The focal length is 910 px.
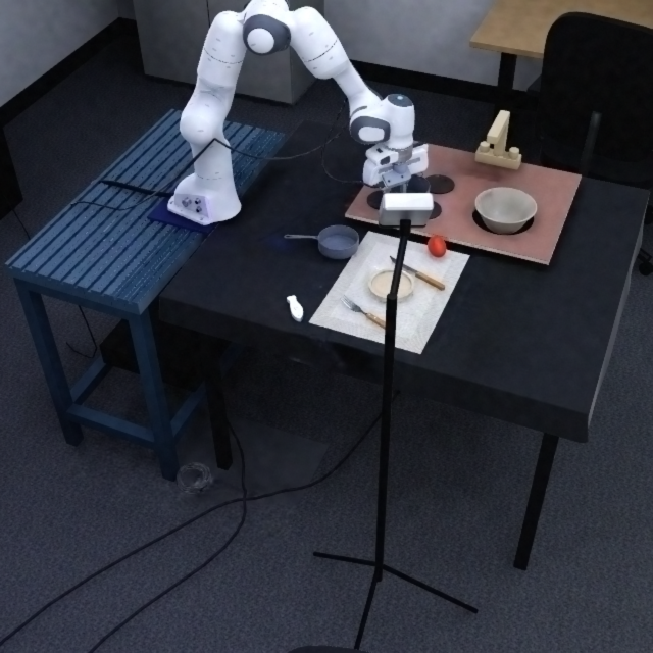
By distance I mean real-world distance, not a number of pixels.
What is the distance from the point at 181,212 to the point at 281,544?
3.546ft

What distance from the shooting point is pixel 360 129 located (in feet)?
8.184

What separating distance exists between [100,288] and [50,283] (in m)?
0.167

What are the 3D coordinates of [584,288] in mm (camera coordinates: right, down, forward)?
(710, -105, 2518)

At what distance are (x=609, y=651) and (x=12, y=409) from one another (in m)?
2.166

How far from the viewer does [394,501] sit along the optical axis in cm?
300.1

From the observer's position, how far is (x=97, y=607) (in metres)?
2.733

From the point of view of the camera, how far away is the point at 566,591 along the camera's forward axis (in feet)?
9.031

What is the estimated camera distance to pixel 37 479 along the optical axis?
3087 millimetres

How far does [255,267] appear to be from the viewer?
2.601 meters

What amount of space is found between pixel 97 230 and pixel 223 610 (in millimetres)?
1205

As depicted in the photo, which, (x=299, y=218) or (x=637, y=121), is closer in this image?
(x=299, y=218)

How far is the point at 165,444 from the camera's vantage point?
2.935 metres

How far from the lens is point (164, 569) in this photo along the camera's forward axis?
2.824m

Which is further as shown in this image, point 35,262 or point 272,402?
point 272,402

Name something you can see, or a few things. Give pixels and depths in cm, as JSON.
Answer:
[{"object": "gray pan", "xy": [347, 240], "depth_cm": 268.2}, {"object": "beige bowl", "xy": [509, 202], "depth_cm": 273.4}, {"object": "white placemat", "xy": [349, 320], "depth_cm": 243.1}]

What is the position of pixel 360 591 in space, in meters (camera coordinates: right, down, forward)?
(0.103, 0.800, 2.762)

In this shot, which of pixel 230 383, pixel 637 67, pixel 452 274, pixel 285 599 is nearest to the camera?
pixel 452 274
